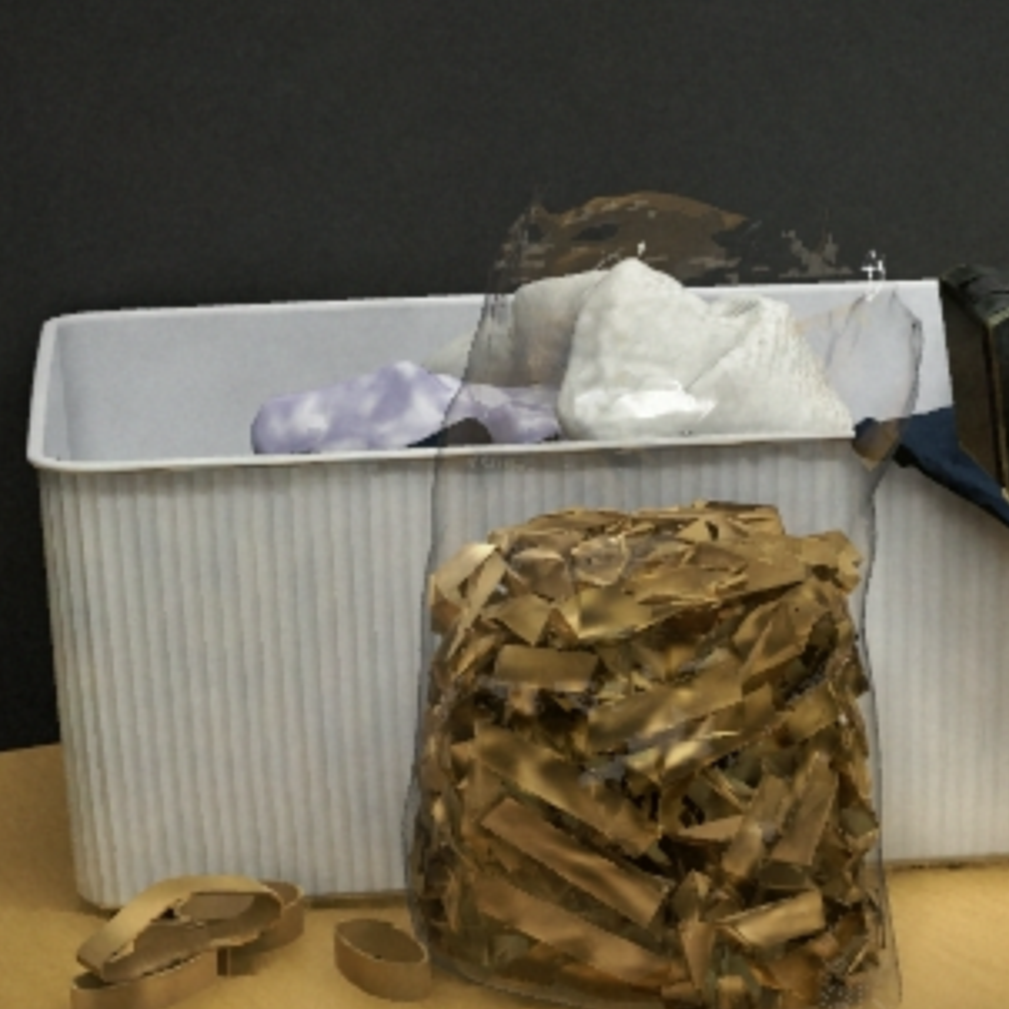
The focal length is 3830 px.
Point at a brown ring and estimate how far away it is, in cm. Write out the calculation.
Location: (165, 953)
Endpoints: (77, 954), (269, 890)
Apparent size = √((269 - 77)² + (954 - 890)²) = 202 px
Actual size ≈ 6.8 cm
Distance = focal length × actual size / apparent size = 3830 × 6.8 / 202 = 128.9 cm
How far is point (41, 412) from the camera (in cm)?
133.3
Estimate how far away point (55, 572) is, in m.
1.276
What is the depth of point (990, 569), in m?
1.323
